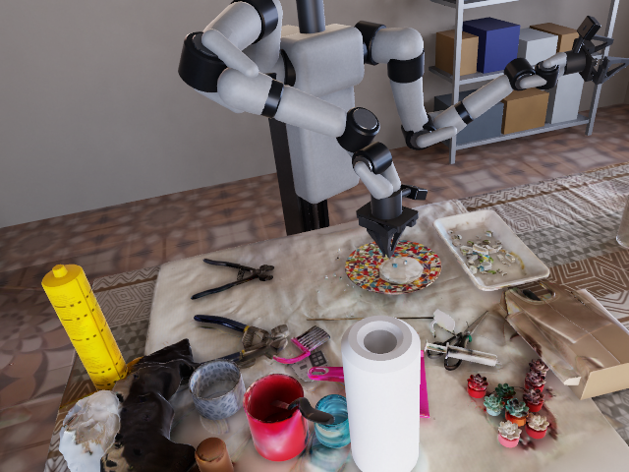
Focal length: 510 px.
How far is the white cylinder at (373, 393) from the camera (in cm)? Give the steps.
Real span ≈ 9.3 cm
Opposite edges: (346, 393), (419, 393)
Span in pixels = 419 - 346 = 73 px
Distance = focal length × real span / span in pixels = 510 × 9.3 / 73 = 65.0 cm
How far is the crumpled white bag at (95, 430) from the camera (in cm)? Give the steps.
Real span ≈ 7.7 cm
Opposite edges: (61, 429), (116, 432)
Span in pixels = √((116 - 61)² + (432 - 429)²) = 55 px
Distance = focal length × real span / span in pixels = 510 × 7.7 / 55 = 71.4 cm
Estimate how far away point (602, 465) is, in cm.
68.9
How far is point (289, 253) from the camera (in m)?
1.194
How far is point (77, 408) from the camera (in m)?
0.773
